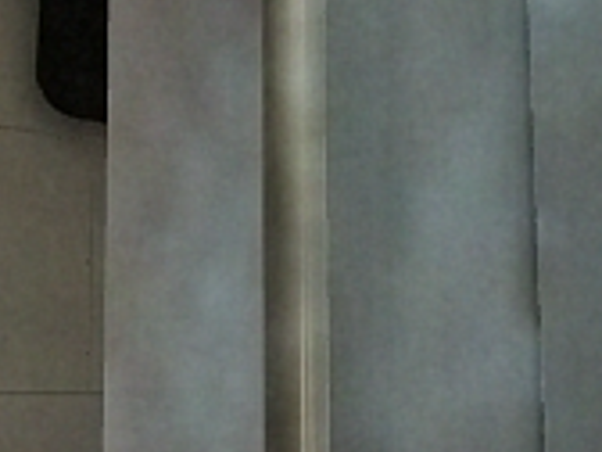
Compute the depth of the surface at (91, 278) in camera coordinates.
roughly 70 cm
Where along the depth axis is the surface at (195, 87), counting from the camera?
roughly 30 cm
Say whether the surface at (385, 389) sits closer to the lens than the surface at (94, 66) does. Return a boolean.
true
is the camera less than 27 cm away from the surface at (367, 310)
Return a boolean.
true
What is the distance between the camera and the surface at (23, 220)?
roughly 68 cm
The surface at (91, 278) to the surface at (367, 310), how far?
roughly 53 cm
